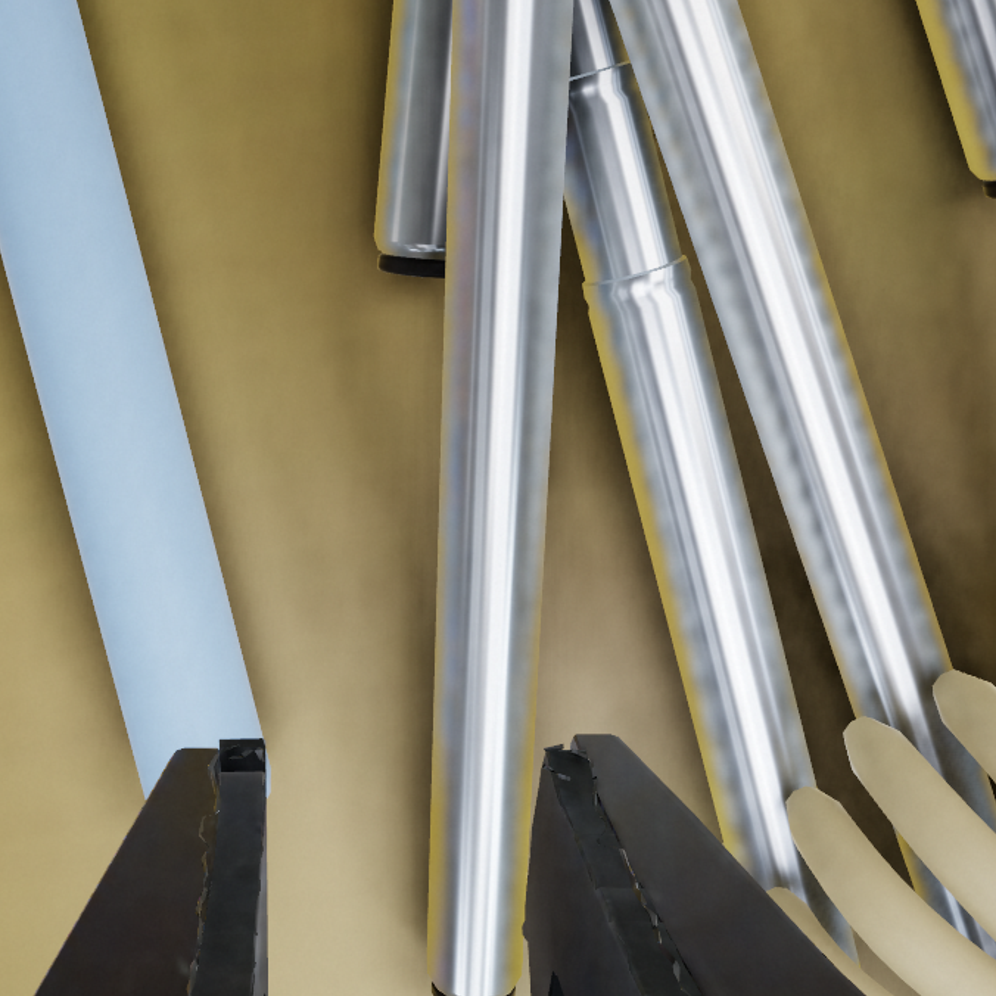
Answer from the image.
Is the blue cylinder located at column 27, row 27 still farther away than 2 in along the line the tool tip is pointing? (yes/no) yes
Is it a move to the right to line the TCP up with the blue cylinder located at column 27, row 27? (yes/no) no
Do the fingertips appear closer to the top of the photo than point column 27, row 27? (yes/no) No.
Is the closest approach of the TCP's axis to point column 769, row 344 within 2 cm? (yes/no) no
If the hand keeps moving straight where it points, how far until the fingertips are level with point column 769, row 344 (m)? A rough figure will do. 0.06 m more.
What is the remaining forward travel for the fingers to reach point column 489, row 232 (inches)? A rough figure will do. 2 in from the fingertips.
